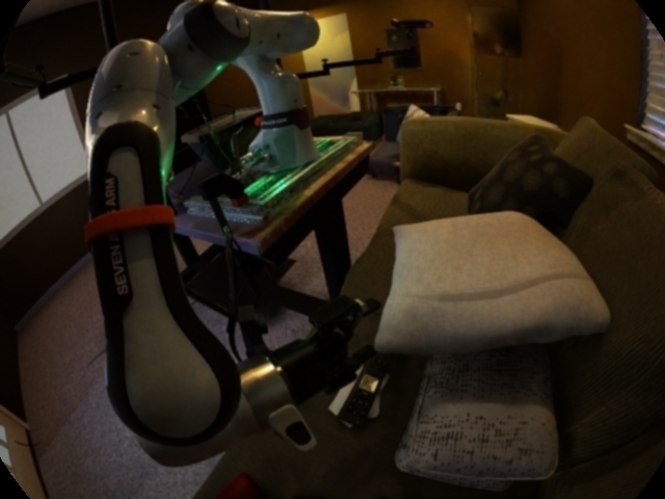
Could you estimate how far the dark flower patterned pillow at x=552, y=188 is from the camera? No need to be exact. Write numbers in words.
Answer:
fifty-nine centimetres
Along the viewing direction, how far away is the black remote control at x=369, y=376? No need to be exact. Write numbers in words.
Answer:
fifty-two centimetres
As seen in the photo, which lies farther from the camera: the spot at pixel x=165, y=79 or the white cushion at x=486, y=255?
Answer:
the white cushion at x=486, y=255
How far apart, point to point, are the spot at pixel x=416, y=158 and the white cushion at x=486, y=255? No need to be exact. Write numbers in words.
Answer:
ninety-three centimetres
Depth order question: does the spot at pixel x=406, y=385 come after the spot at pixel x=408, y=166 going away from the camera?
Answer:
no
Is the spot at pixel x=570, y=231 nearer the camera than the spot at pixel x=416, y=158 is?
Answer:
yes
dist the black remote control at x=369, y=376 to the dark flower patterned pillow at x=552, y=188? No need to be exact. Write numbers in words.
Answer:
seventy-two centimetres
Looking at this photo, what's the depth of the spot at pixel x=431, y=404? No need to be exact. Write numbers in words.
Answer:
thirty-six centimetres
